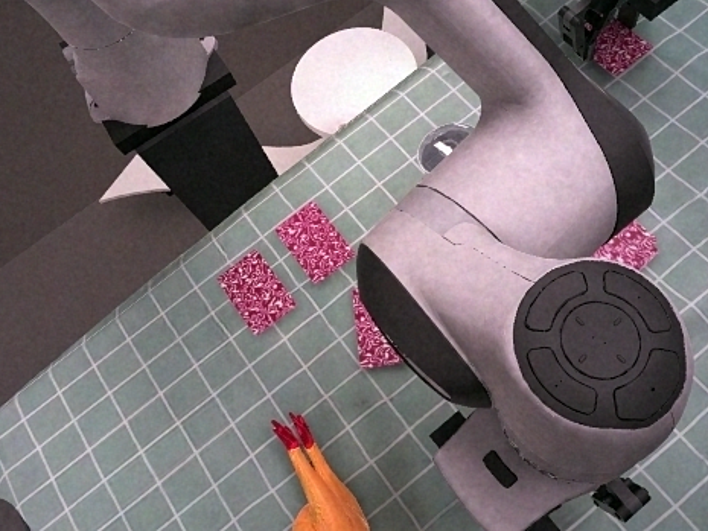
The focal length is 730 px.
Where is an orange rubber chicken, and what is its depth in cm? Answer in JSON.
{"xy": [323, 498], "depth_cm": 63.8}
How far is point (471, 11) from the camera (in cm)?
35.0
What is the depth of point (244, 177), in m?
1.092
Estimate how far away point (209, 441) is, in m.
0.753
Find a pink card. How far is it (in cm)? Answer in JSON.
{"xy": [242, 277], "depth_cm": 82.1}
